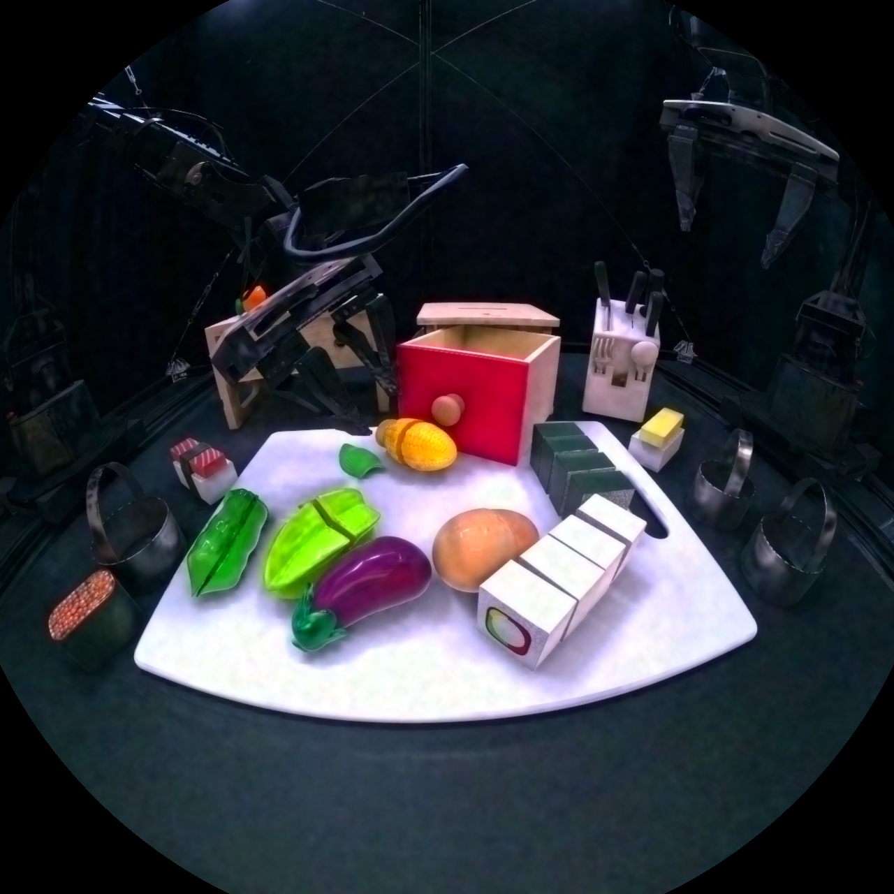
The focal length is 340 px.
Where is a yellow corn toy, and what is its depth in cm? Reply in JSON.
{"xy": [416, 451], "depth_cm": 25.2}
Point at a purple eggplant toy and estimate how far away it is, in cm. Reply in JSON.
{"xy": [318, 620], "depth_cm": 13.0}
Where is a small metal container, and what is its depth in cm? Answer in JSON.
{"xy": [722, 499], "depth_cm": 19.4}
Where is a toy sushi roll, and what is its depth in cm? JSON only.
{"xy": [108, 605], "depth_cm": 11.1}
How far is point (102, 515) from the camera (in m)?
0.214
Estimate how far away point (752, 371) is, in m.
0.490
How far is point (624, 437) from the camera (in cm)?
33.6
